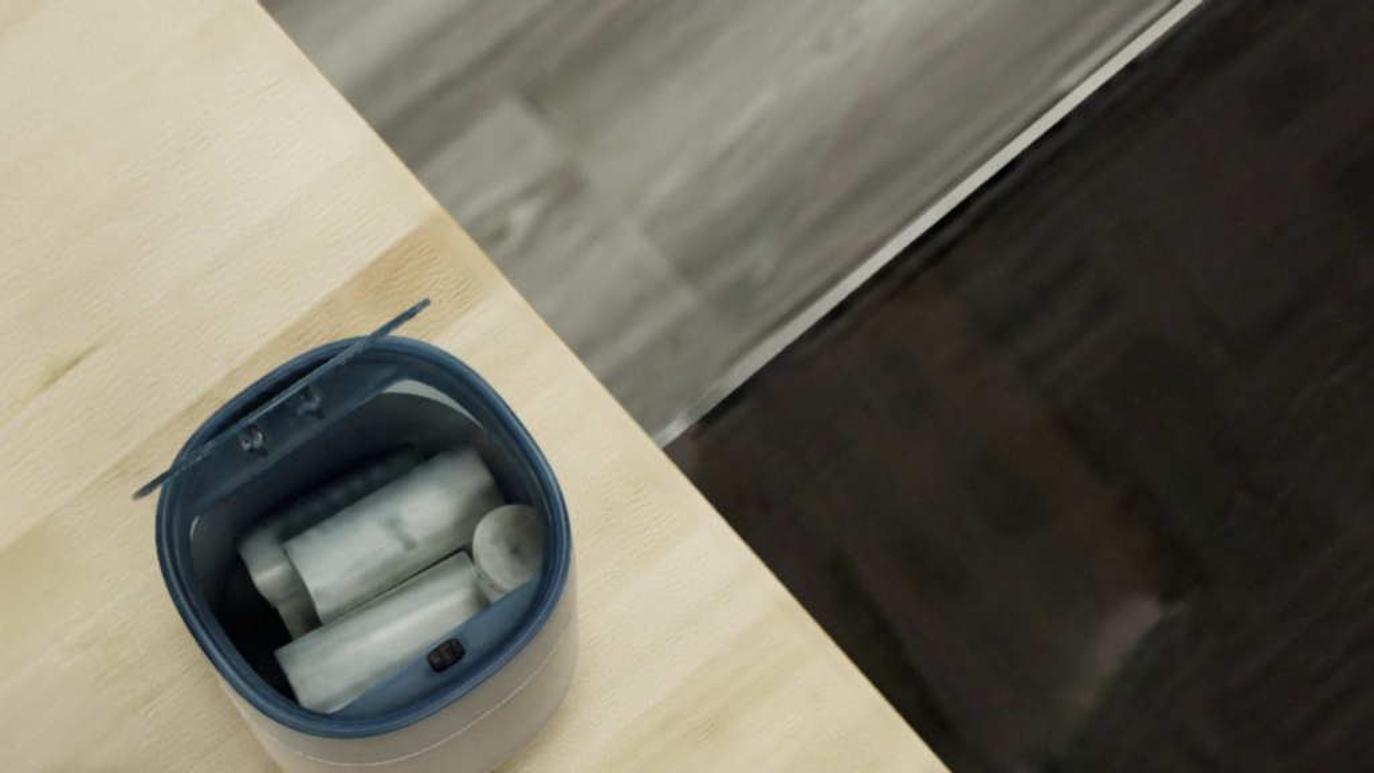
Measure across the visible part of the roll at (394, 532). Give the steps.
True span ~ 8.1 cm
Edge pixels: (301, 586), (492, 476)
Span in pixels = sqrt((492 - 301)**2 + (586 - 476)**2) = 220 px
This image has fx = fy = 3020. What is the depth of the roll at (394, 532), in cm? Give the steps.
Depth = focal length * true span / span in pixels = 3020 * 8.1 / 220 = 111.2 cm
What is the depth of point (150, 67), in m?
1.24
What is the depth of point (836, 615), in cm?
204.8
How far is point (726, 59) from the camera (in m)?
2.18
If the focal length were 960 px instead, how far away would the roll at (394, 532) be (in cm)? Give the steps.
Depth = focal length * true span / span in pixels = 960 * 8.1 / 220 = 35.3 cm
